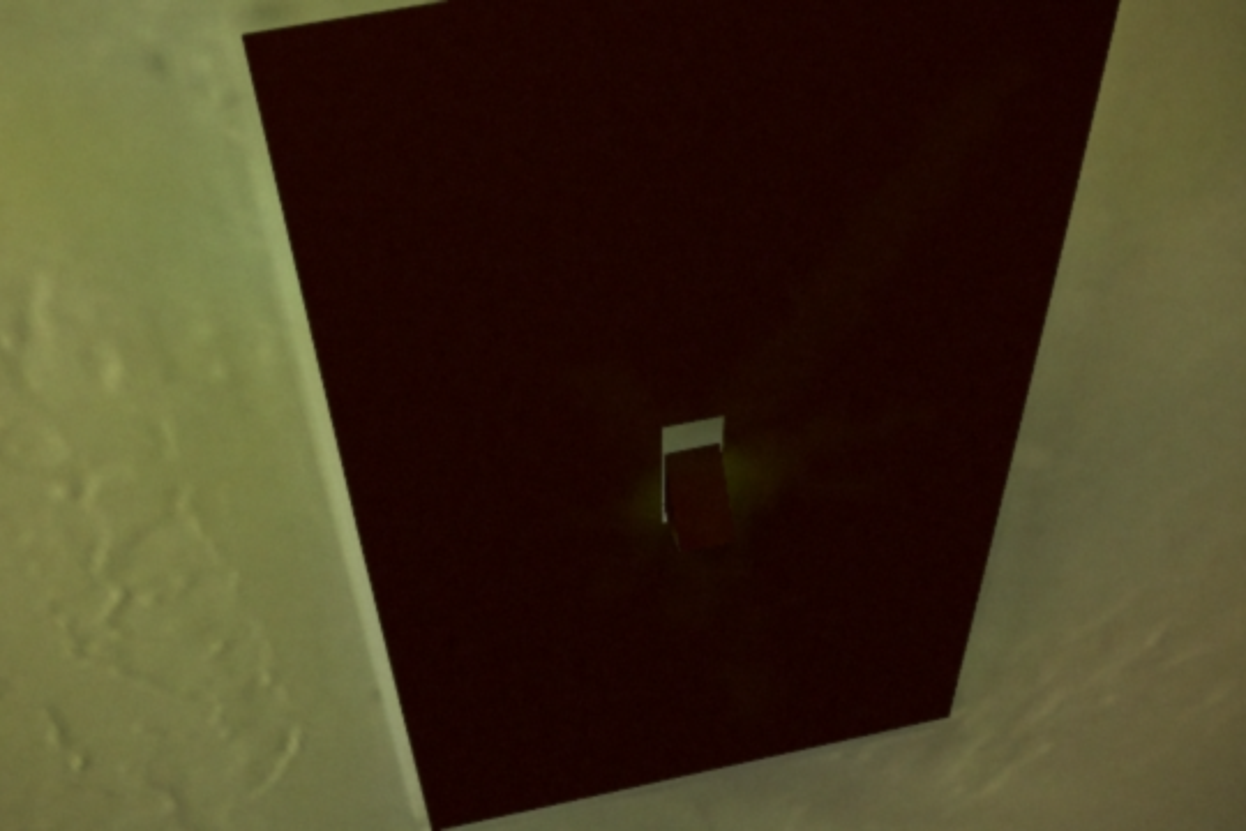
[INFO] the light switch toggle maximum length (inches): 0.5
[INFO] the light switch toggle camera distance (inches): 5.9
